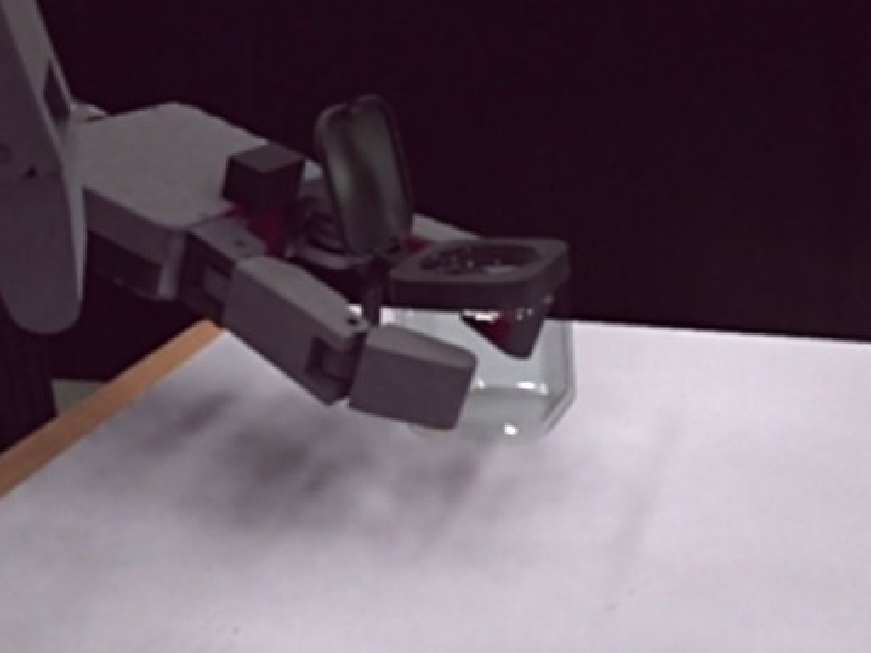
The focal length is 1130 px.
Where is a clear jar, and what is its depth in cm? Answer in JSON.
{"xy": [487, 295], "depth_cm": 49.5}
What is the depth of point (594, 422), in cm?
62.1
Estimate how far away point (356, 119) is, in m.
0.544
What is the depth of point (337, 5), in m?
2.022
